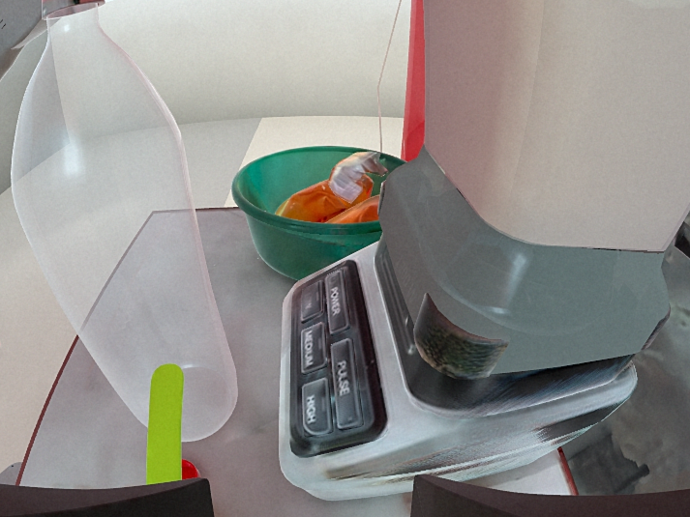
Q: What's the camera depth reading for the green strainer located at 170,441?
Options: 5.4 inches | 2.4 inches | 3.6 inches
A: 5.4 inches
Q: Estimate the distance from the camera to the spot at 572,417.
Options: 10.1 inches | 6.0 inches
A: 6.0 inches
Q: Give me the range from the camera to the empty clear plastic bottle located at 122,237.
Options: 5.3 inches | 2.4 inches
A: 5.3 inches
